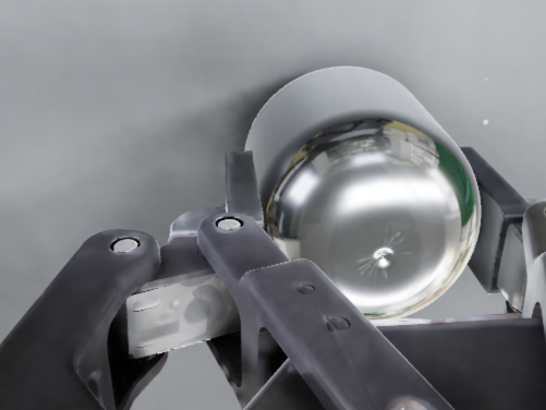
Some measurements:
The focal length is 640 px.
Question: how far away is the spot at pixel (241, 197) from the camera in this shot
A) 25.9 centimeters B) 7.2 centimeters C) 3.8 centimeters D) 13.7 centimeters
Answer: D)

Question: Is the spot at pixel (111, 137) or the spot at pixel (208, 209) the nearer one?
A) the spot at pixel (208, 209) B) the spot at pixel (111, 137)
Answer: A)

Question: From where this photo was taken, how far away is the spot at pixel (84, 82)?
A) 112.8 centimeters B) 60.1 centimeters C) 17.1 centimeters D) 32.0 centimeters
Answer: C)

